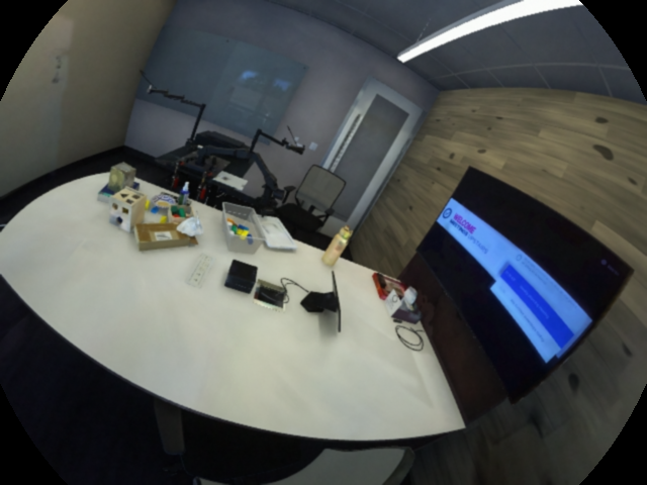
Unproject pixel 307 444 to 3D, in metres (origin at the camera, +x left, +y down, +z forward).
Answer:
(0.095, 1.226, 1.120)

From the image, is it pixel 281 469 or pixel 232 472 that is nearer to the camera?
pixel 232 472

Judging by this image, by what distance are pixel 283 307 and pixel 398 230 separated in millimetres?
2019

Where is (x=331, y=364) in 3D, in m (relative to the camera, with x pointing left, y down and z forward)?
(-0.030, 0.478, 0.872)

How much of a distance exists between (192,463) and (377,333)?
1.02 meters

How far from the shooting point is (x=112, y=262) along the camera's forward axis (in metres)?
0.70

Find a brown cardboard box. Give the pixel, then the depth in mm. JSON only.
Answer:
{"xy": [146, 233], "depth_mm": 853}

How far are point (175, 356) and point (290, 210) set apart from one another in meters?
2.17

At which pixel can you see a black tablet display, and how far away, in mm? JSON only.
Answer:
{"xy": [317, 301], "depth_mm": 1108}

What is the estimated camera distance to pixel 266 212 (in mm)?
1451

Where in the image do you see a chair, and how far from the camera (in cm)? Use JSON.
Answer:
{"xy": [318, 187], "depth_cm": 288.8}

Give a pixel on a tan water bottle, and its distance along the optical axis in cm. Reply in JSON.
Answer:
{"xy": [334, 249], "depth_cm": 146.0}

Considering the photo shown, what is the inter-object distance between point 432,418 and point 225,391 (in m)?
0.86

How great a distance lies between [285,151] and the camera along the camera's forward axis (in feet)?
10.36

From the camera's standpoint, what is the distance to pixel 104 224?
0.80 m

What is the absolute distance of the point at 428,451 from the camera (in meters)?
1.10

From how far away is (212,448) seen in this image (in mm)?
570

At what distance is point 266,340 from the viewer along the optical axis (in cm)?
83.2

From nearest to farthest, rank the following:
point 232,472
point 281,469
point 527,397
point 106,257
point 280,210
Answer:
1. point 232,472
2. point 106,257
3. point 527,397
4. point 281,469
5. point 280,210

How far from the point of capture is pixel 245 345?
76.7 centimetres

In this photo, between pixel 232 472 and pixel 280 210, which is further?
pixel 280 210
